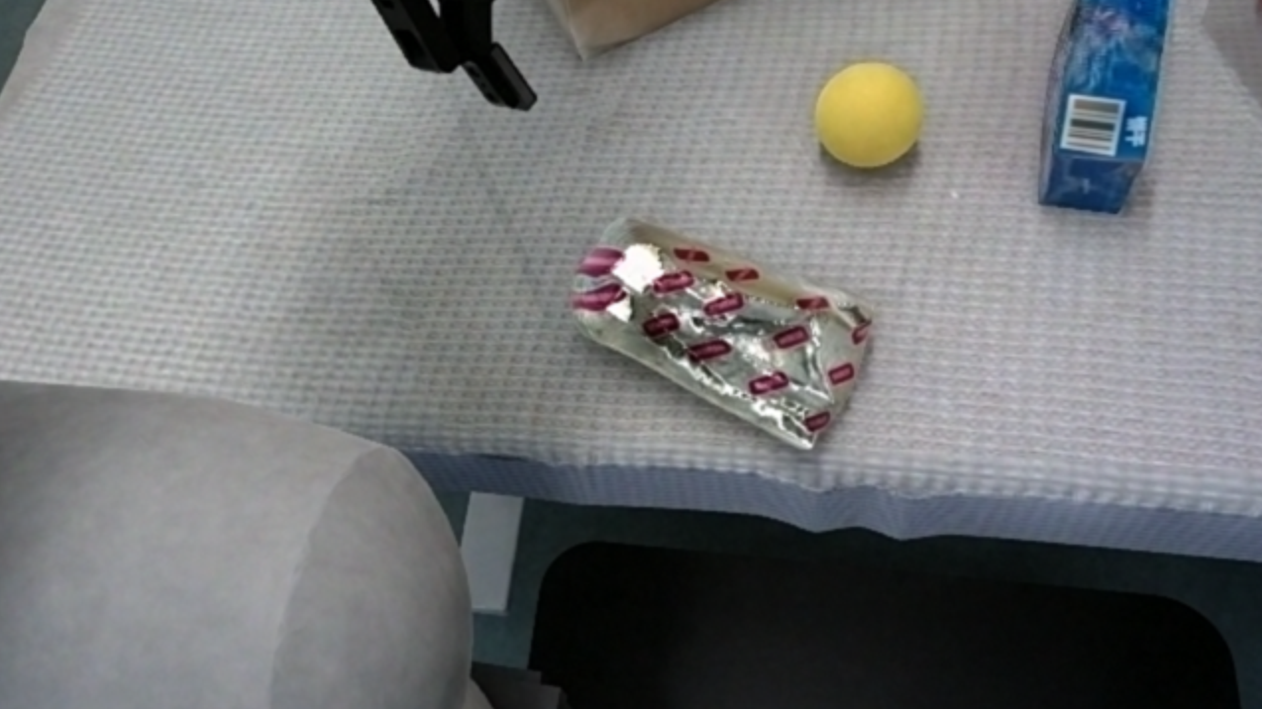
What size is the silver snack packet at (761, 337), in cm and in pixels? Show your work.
Actual span ≈ 16.0 cm
Opposite edges: (592, 253), (853, 384)
Span in pixels = √((853 - 592)² + (384 - 253)²) = 292 px
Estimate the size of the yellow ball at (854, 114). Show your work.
Actual span ≈ 6.1 cm
Opposite edges: (816, 114), (923, 114)
Span in pixels = 923 - 816 = 107 px
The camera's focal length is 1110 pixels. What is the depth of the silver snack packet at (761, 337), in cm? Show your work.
Depth = focal length · actual span / span in pixels = 1110 · 16.0 / 292 = 60.8 cm
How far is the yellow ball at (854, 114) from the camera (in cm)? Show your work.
Depth = focal length · actual span / span in pixels = 1110 · 6.1 / 107 = 63.3 cm
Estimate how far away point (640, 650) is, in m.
1.126
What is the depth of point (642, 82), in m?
0.768
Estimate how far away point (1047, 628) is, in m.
1.063
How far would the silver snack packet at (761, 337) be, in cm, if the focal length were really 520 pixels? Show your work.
Depth = focal length · actual span / span in pixels = 520 · 16.0 / 292 = 28.5 cm
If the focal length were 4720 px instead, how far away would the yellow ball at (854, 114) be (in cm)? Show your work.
Depth = focal length · actual span / span in pixels = 4720 · 6.1 / 107 = 269.1 cm
